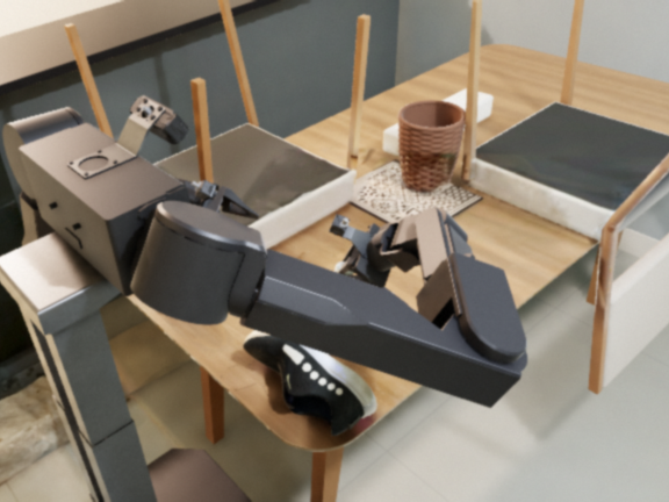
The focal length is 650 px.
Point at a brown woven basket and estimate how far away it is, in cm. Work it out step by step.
Location: (431, 149)
Opposite edges: (432, 99), (432, 191)
Size in the image = 191 - 99 = 92 px
True size ~ 23.4 cm
Distance from the camera = focal length * true size / size in the image = 650 * 23.4 / 92 = 165.3 cm
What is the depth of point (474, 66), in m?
1.481
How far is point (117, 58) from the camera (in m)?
2.184
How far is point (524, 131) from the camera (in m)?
1.705
